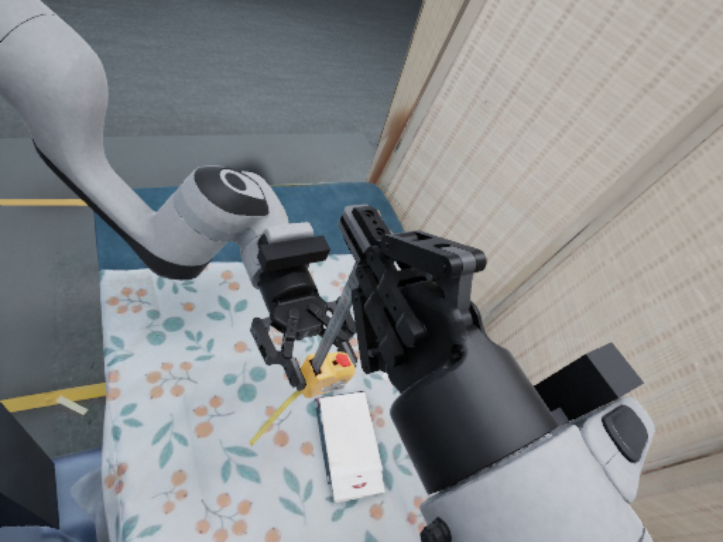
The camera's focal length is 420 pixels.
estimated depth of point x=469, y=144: 39.9 in
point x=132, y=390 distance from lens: 27.3 in
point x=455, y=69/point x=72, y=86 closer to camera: point x=72, y=86
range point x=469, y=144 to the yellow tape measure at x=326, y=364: 28.7 in
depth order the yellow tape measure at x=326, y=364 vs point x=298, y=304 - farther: point x=298, y=304
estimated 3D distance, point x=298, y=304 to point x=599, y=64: 27.8 in
